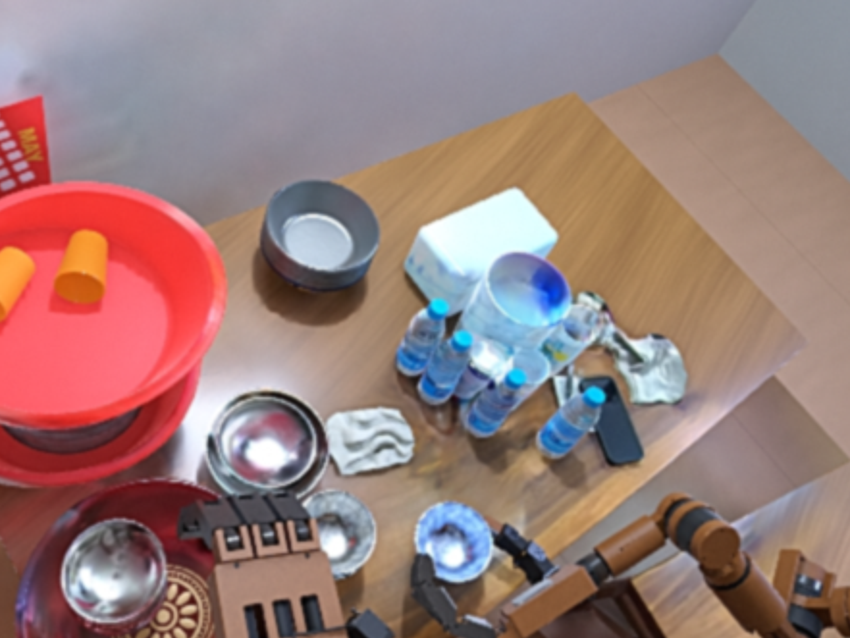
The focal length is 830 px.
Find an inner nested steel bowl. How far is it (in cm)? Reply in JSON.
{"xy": [245, 440], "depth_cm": 127.4}
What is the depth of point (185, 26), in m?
1.633
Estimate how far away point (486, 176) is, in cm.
174.6
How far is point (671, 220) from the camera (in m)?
1.832
